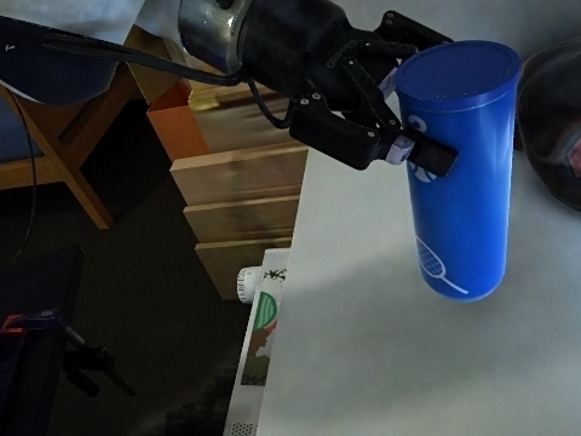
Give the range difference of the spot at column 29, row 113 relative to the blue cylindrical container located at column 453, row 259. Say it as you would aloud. One hundred thirty centimetres.
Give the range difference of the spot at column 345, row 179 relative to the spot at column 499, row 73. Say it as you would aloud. Thirty-five centimetres.
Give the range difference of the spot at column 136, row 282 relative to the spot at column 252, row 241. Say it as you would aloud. Thirty-eight centimetres.
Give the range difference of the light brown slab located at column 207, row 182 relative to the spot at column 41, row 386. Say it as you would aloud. Seventy-five centimetres.
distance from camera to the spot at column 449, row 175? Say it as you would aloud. Thirty-two centimetres.
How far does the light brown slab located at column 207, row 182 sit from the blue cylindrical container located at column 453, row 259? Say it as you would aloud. One hundred one centimetres.
